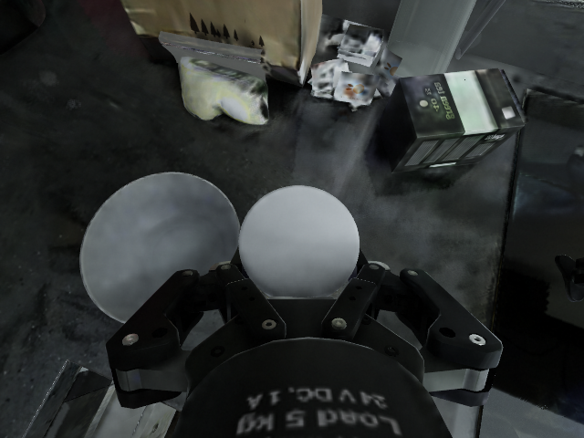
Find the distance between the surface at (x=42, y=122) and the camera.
0.435m
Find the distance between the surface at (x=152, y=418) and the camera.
0.759m
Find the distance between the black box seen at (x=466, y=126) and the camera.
0.333m
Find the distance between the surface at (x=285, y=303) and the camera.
0.126m
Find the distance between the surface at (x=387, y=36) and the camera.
0.497m
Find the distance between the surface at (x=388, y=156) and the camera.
0.414m
